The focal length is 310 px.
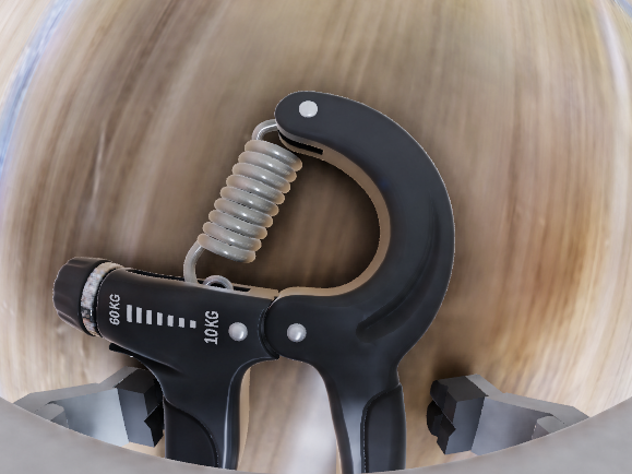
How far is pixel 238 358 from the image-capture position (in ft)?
0.20

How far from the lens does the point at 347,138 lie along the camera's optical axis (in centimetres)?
6.5

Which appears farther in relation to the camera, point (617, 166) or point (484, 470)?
point (617, 166)

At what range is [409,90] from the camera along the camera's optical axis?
83 mm

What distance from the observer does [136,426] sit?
0.206 ft

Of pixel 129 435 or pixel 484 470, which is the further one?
pixel 129 435

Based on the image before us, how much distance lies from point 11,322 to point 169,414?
0.289ft

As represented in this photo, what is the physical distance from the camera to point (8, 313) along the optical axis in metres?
0.08

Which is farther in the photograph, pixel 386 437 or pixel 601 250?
pixel 601 250

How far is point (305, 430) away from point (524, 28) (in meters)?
0.17

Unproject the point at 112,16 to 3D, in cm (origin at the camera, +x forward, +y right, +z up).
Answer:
(8.0, -7.6, 8.4)

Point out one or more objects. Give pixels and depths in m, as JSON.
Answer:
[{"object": "black hand grip exerciser", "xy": [173, 338], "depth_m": 0.062}]

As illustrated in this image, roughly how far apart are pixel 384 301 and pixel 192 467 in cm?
4.8

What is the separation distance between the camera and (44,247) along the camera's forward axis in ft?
0.26

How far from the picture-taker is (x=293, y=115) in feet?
0.21

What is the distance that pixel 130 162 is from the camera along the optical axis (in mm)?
81

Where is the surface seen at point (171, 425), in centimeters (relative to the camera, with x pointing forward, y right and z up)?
(6.0, -3.4, -4.5)

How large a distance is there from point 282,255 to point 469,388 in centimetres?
6.3
